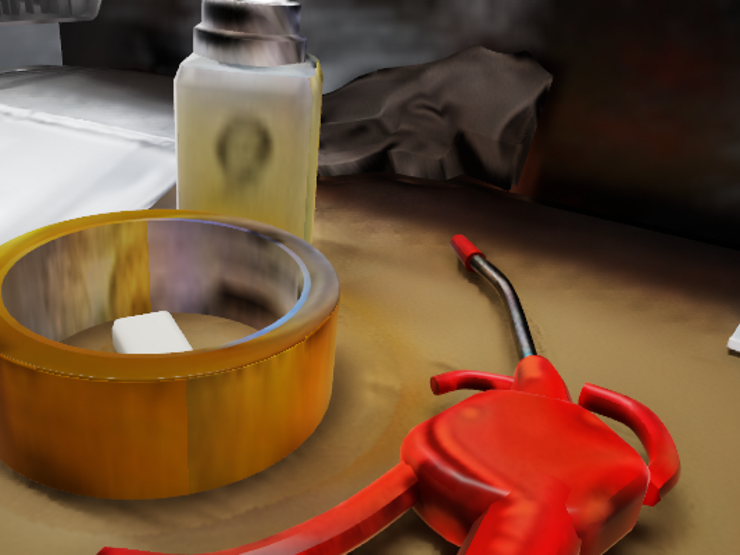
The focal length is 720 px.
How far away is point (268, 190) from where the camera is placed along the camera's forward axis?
0.27 metres

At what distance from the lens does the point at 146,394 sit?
0.550ft

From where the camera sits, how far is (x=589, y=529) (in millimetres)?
159

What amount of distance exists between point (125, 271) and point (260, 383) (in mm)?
96

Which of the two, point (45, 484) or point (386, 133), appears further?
point (386, 133)

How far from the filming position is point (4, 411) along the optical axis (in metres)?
0.18

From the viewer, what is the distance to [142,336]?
0.748 feet

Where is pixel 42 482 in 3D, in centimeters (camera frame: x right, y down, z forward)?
(-8.3, 5.2, 18.2)

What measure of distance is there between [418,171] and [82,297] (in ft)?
0.74

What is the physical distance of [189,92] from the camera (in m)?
0.25

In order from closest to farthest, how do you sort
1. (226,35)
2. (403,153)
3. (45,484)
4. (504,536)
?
1. (504,536)
2. (45,484)
3. (226,35)
4. (403,153)

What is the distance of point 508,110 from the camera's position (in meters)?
0.40

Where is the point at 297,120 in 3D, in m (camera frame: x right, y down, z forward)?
(-0.026, -0.057, 0.259)

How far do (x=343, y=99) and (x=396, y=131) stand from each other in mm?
40

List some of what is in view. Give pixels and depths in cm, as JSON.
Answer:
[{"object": "red air blow gun", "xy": [557, 476], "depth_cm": 16.9}, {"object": "amber tape roll", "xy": [93, 448], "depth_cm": 17.4}, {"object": "grey work glove", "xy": [447, 136], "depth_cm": 41.8}]

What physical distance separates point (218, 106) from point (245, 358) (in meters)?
0.12

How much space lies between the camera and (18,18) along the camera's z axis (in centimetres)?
42.3

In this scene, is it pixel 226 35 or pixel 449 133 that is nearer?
pixel 226 35
